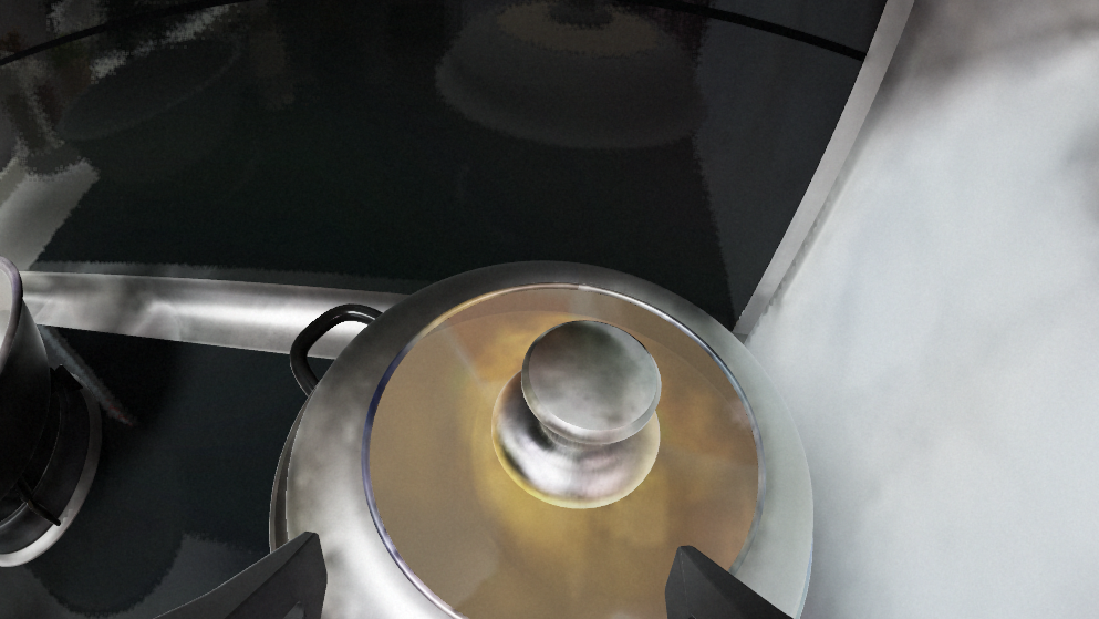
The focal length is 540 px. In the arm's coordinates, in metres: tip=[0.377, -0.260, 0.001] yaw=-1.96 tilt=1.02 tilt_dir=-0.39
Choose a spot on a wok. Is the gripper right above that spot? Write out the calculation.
Wok: at (345, 315)
Going straight down, the gripper lands at: (492, 615)
Offset right in the picture ~ -0.096 m
Offset up in the picture ~ 0.179 m
Picture right, in the arm's axes = (cos(yaw), sin(yaw)) = (cos(-1.96), sin(-1.96)) = (-0.379, -0.925)
Picture up, in the arm's axes = (-sin(yaw), cos(yaw)) = (0.925, -0.379)
Move = offset right * picture right + offset up * picture up = -0.096 * (-0.379, -0.925) + 0.179 * (0.925, -0.379) = (0.202, 0.021) m
Goal = tip + move = (0.377, -0.260) + (0.202, 0.021) = (0.579, -0.239) m
Length of the move = sqrt(0.202**2 + 0.021**2) = 0.203 m
Lined up (within 0.02 m)? 0.203 >= 0.02, so no
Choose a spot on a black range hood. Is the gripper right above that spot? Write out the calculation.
Black range hood: at (238, 99)
Going straight down, the gripper lands at: (492, 615)
Offset right in the picture ~ -0.186 m
Offset up in the picture ~ 0.296 m
Picture right, in the arm's axes = (cos(yaw), sin(yaw)) = (cos(-1.96), sin(-1.96)) = (-0.379, -0.925)
Picture up, in the arm's axes = (-sin(yaw), cos(yaw)) = (0.925, -0.379)
Move = offset right * picture right + offset up * picture up = -0.186 * (-0.379, -0.925) + 0.296 * (0.925, -0.379) = (0.344, 0.060) m
Goal = tip + move = (0.377, -0.260) + (0.344, 0.060) = (0.721, -0.200) m
Length of the move = sqrt(0.344**2 + 0.060**2) = 0.349 m
Lined up (within 0.02 m)? 0.349 >= 0.02, so no
